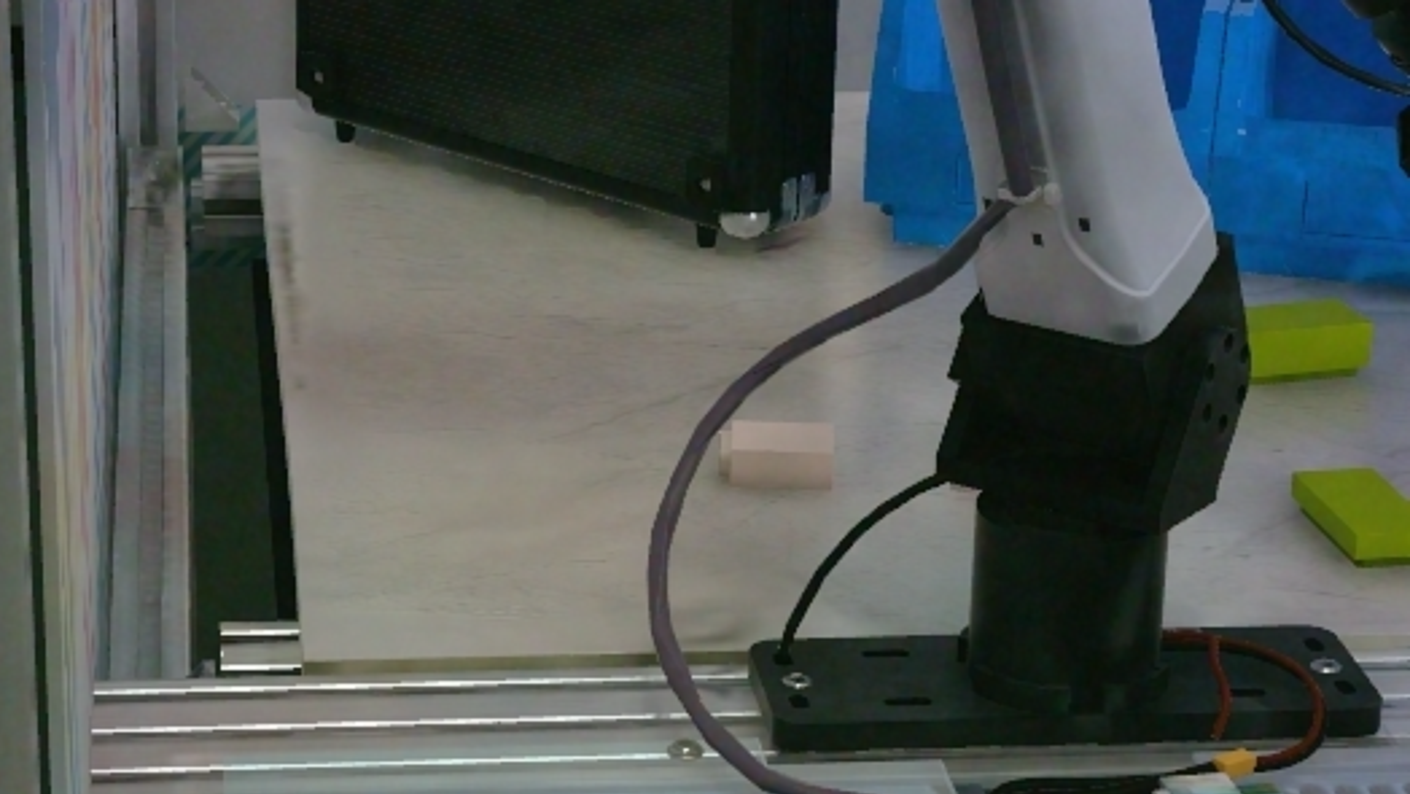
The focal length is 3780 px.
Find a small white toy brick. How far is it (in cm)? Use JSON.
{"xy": [795, 450], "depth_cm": 142.2}
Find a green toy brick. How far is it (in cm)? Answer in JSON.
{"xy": [1309, 353], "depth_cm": 154.1}
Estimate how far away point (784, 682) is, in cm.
122.9
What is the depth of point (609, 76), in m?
1.71
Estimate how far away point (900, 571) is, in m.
1.35
